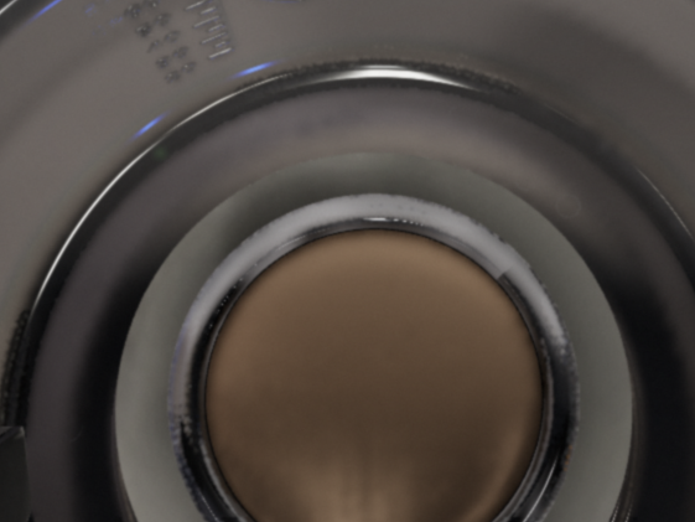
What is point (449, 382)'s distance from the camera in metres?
0.10

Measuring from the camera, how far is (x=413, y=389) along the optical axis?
10.4 cm

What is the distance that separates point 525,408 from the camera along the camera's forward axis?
10.5 cm

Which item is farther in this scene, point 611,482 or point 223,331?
point 611,482

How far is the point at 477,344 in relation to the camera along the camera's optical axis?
4.14 inches

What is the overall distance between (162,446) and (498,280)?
5.2 cm

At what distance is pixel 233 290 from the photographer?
109 millimetres

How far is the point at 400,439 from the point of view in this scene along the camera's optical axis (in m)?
0.10

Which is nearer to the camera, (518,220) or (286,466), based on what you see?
(286,466)

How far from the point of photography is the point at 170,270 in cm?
13.6

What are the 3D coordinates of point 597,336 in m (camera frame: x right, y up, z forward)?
(0.034, -0.010, 0.132)

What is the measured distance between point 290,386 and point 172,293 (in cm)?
3.7

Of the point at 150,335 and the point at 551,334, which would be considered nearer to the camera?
the point at 551,334

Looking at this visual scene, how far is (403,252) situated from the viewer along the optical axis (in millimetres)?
108

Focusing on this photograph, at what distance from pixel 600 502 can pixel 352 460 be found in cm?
4.3

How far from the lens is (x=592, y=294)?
0.13 metres

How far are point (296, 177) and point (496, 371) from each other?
46 mm

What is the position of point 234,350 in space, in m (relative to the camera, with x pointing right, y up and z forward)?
(-0.012, -0.010, 0.107)

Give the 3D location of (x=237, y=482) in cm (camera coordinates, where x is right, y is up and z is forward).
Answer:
(-1.2, -2.3, 10.5)
